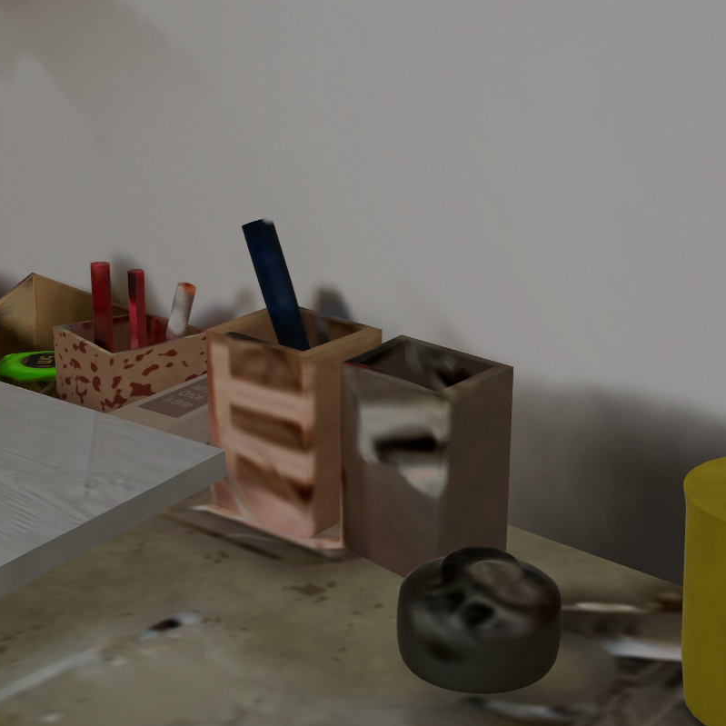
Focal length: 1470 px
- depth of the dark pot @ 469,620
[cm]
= 76.9
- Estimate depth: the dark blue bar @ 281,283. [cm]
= 100.7
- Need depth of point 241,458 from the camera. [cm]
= 98.7
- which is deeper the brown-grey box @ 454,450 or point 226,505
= point 226,505
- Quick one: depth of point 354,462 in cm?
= 92.5
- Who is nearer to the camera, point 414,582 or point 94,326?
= point 414,582
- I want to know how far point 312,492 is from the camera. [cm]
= 95.8
